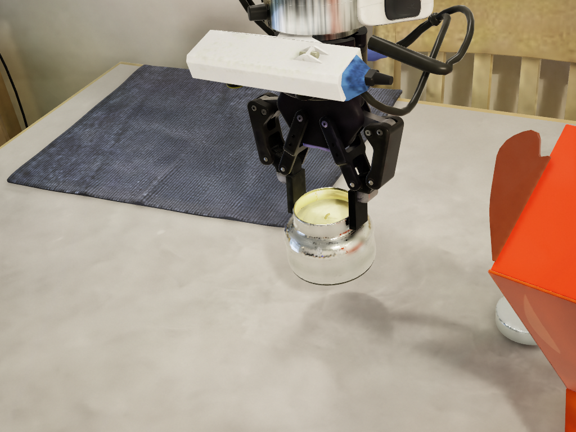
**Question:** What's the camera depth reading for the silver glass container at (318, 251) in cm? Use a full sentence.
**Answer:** The silver glass container at (318, 251) appears at a camera distance of 77.0 cm.

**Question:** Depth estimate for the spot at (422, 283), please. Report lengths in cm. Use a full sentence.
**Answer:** The z-distance from the camera to the spot at (422, 283) is 85.8 cm.

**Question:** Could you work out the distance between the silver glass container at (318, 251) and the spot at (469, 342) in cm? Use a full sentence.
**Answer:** The 3D distance between the silver glass container at (318, 251) and the spot at (469, 342) comes to 15.7 cm.

